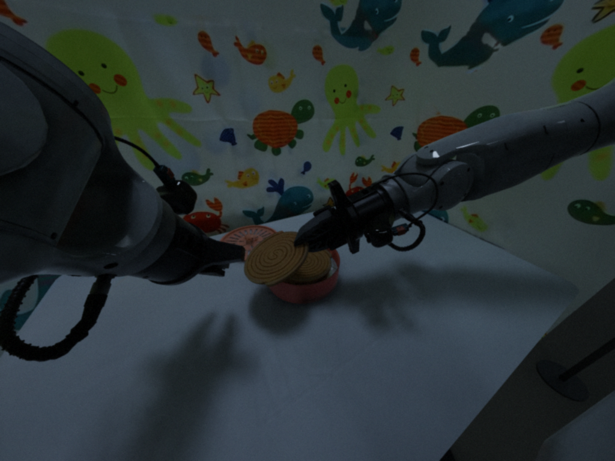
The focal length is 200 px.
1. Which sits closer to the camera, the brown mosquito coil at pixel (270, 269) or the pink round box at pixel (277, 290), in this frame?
Looking at the brown mosquito coil at pixel (270, 269) and the pink round box at pixel (277, 290), the camera sits closer to the brown mosquito coil.
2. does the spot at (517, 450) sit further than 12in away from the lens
yes
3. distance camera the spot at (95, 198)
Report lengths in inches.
Looking through the camera, the spot at (95, 198) is about 5.8in away.
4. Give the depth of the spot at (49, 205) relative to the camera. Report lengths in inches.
Seen from the camera, the spot at (49, 205) lies at a depth of 3.6in.
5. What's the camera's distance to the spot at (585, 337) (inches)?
Seen from the camera, the spot at (585, 337) lies at a depth of 42.6in.
